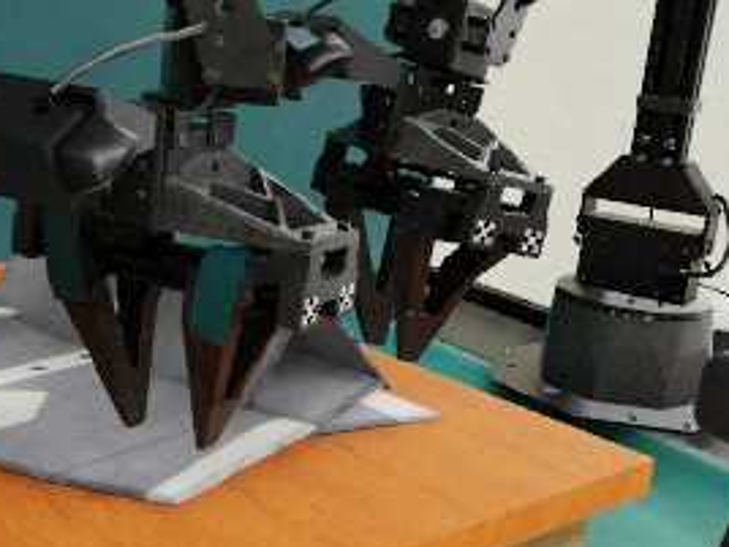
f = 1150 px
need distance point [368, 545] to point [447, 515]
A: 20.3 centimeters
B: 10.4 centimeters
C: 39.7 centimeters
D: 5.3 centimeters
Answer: D
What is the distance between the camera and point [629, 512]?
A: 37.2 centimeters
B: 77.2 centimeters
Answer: B
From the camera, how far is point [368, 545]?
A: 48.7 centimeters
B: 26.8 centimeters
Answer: A
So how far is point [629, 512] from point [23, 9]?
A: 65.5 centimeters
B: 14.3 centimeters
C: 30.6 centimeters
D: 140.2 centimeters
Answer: A
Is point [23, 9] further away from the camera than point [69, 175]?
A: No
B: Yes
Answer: B
